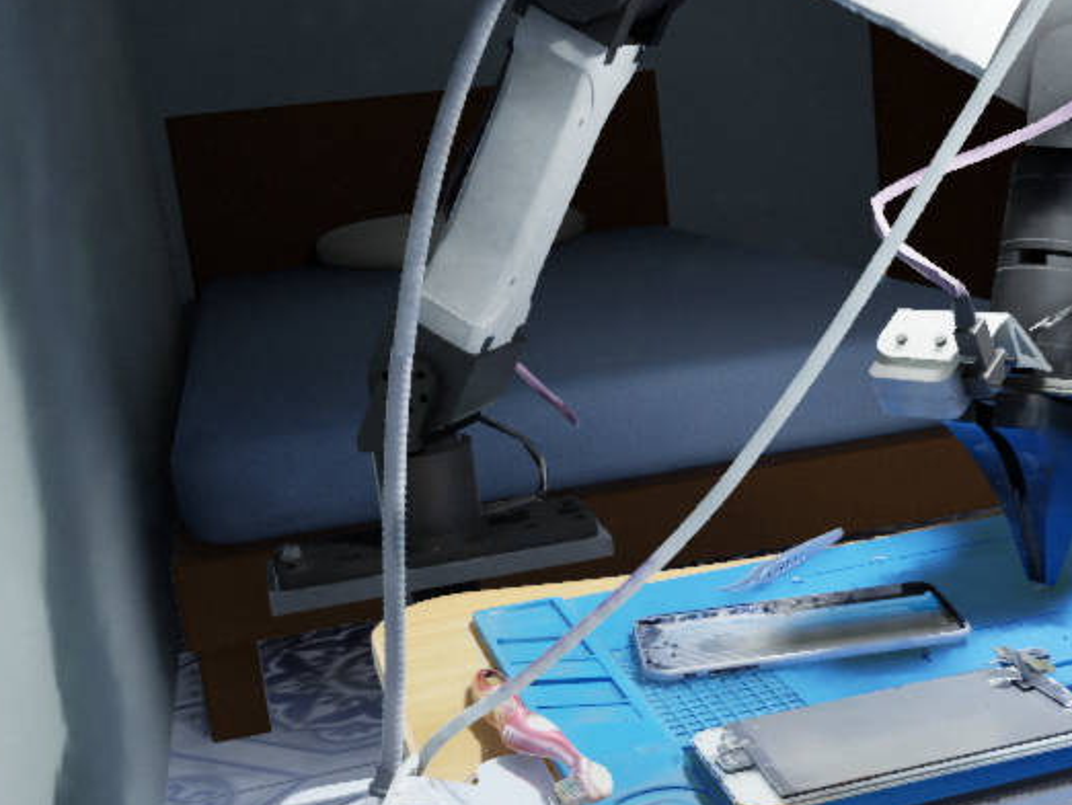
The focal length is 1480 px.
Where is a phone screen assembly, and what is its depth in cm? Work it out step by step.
Position in the image: (746, 762)
Endpoints: (708, 770), (1065, 689)
Size in pixels = sqrt((1065 - 708)^2 + (770 - 689)^2) = 366 px
True size: about 15.2 cm
Depth = focal length * true size / size in pixels = 1480 * 15.2 / 366 = 61.5 cm
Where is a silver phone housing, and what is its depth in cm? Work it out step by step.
Position in the image: (656, 637)
Endpoints: (637, 650), (954, 609)
Size in pixels = sqrt((954 - 637)^2 + (650 - 609)^2) = 320 px
True size: about 15.9 cm
Depth = focal length * true size / size in pixels = 1480 * 15.9 / 320 = 73.5 cm
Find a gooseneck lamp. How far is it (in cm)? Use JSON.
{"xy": [397, 372], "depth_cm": 53.1}
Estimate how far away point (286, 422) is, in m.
1.762
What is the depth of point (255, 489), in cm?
173.7
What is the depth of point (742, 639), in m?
0.728
